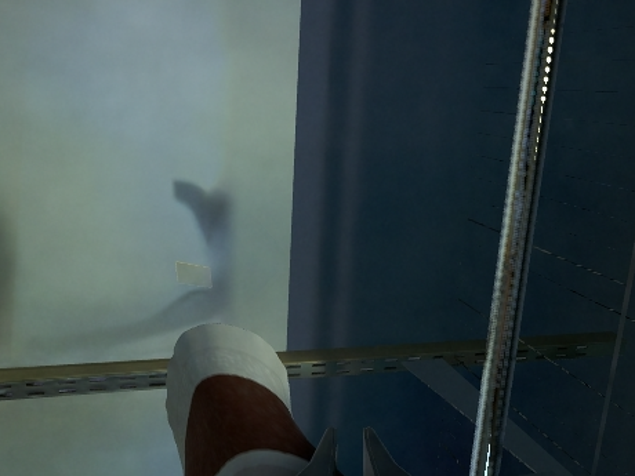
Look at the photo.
How much is the distance from the spot at pixel [493, 122] to the spot at pixel [366, 462]?
Options: 27 inches | 61 inches | 41 inches | 18 inches
27 inches
Along the viewing direction, how far away is the spot at pixel [410, 202]?
Options: 9 inches | 13 inches | 31 inches | 20 inches
31 inches
So how far is the spot at pixel [336, 155] from the spot at pixel [457, 184]?
Options: 6 inches | 3 inches
6 inches
What distance is the spot at pixel [366, 462] from the camera at?
Options: 5 inches | 4 inches | 7 inches
7 inches
